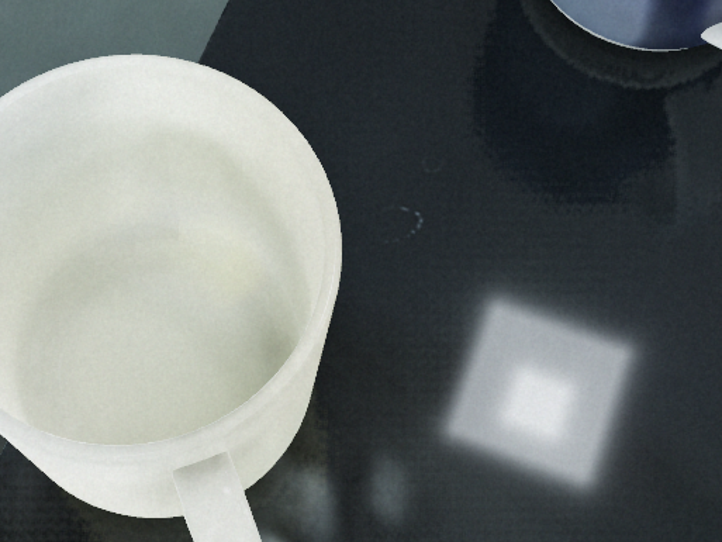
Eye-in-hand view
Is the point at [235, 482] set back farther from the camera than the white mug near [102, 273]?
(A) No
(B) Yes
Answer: (A) No
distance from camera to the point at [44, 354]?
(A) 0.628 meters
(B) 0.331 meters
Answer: (B) 0.331 meters
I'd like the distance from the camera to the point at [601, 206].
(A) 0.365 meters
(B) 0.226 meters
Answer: (A) 0.365 meters
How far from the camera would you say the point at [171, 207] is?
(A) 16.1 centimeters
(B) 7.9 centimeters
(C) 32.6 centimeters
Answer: (C) 32.6 centimeters
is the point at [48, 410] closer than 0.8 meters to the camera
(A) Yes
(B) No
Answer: (A) Yes
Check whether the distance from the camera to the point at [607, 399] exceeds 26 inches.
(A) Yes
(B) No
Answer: (B) No
